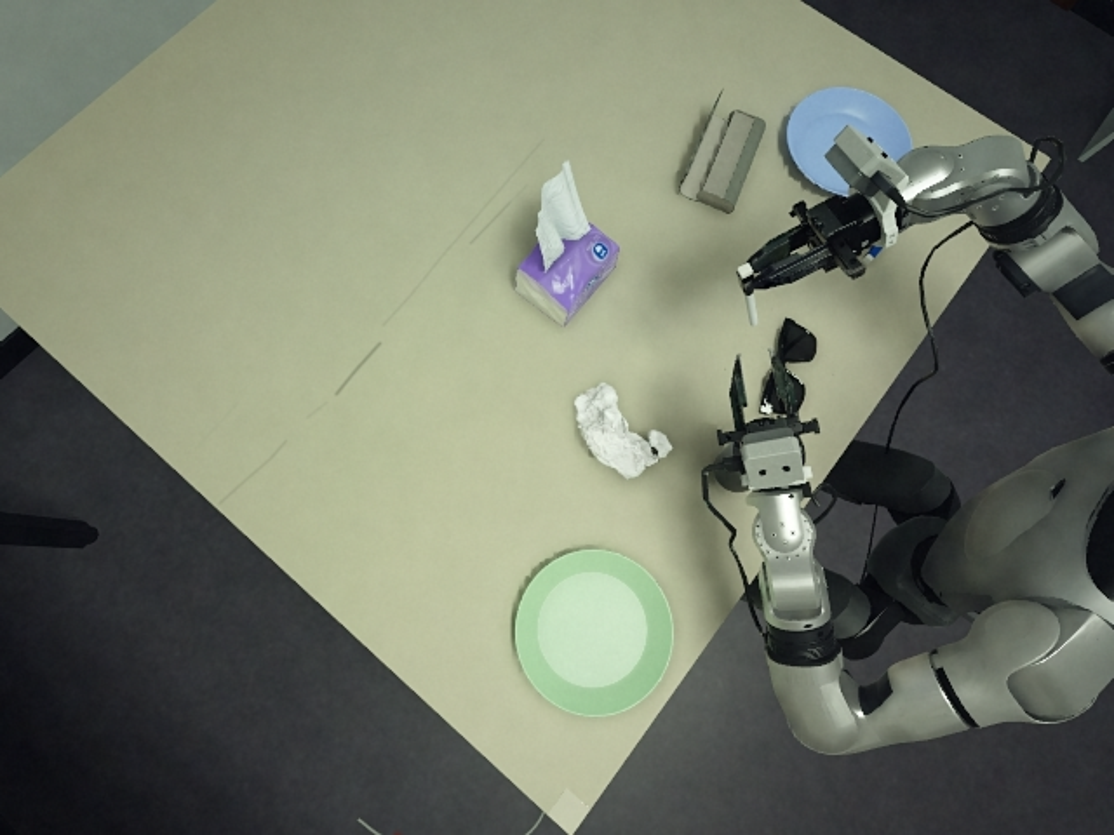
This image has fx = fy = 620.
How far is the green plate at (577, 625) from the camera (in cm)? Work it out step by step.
Actual span ≈ 18.8 cm
Edge pixels: (594, 549), (594, 716)
Span in the image = 716 - 549 = 167 px
Depth = focal length × actual span / span in the image = 620 × 18.8 / 167 = 69.8 cm
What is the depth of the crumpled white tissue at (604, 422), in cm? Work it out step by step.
Actual span ≈ 12.7 cm
Edge pixels: (577, 398), (650, 464)
Span in the image = √((650 - 577)² + (464 - 398)²) = 98 px
Depth = focal length × actual span / span in the image = 620 × 12.7 / 98 = 80.3 cm
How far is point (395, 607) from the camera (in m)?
0.750
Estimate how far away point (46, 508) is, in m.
1.509
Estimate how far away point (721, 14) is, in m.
0.989
